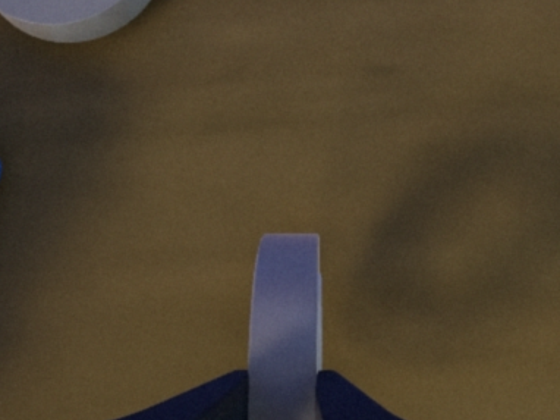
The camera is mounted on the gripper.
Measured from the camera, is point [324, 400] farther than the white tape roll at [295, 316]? no
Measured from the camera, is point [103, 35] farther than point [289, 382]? yes
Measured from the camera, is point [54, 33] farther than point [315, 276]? yes
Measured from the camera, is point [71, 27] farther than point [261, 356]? yes
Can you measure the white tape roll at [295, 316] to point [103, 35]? around 10.5 centimetres
